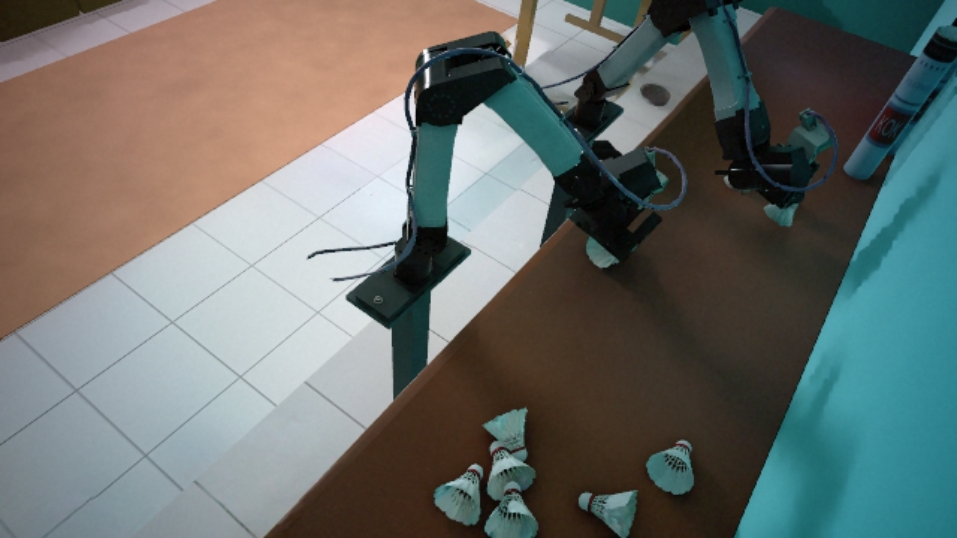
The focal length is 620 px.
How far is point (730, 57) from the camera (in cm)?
103.9
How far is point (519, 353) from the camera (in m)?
1.014
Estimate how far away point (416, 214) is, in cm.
93.1
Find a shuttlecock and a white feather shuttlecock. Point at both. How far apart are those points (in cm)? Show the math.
Shuttlecock: at (619, 516), depth ≈ 79.8 cm
White feather shuttlecock: at (681, 452), depth ≈ 87.8 cm
Difference across the image ≈ 12.1 cm
Depth difference = 87.8 - 79.8 = 8.0 cm
Straight-line distance = sqrt(difference across the image^2 + depth difference^2) = sqrt(12.1^2 + 8.0^2) = 14.5 cm
